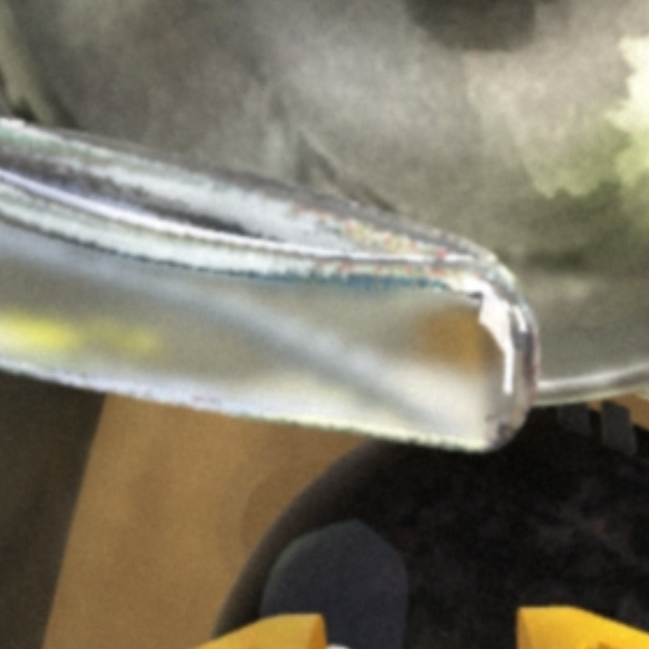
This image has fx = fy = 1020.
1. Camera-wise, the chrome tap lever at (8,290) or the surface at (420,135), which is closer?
The chrome tap lever at (8,290).
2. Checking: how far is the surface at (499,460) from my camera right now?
13.8 inches.
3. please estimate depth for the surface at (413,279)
5.1 inches.
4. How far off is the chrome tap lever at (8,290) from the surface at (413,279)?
2.4 inches.
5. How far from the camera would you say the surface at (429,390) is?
5.2 inches.
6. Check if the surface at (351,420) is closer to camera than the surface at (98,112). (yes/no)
Yes.
